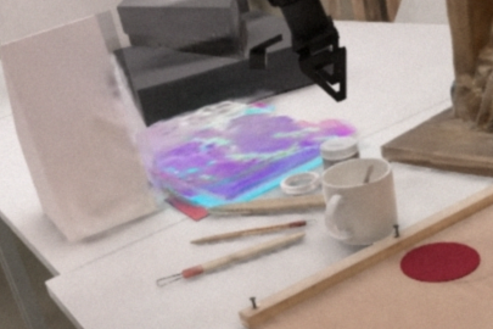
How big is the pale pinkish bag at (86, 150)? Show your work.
Real size ≈ 33.0 cm
Edge pixels: (50, 29), (110, 227)
Size in pixels = √((110 − 50)² + (227 − 29)²) = 207 px
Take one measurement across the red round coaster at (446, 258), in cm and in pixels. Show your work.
Real size ≈ 8.9 cm
Edge pixels: (400, 262), (479, 262)
Size in pixels = 479 − 400 = 79 px
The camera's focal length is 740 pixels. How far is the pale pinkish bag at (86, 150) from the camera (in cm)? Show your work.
Depth = focal length × real size ÷ size in pixels = 740 × 33.0 ÷ 207 = 118.0 cm
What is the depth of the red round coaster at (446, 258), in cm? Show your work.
Depth = focal length × real size ÷ size in pixels = 740 × 8.9 ÷ 79 = 83.4 cm
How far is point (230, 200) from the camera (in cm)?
119.6
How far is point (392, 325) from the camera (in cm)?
77.9
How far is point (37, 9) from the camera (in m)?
2.33
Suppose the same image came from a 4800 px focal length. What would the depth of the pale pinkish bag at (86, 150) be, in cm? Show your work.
Depth = focal length × real size ÷ size in pixels = 4800 × 33.0 ÷ 207 = 765.2 cm
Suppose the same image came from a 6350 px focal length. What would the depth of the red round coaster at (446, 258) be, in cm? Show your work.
Depth = focal length × real size ÷ size in pixels = 6350 × 8.9 ÷ 79 = 715.4 cm
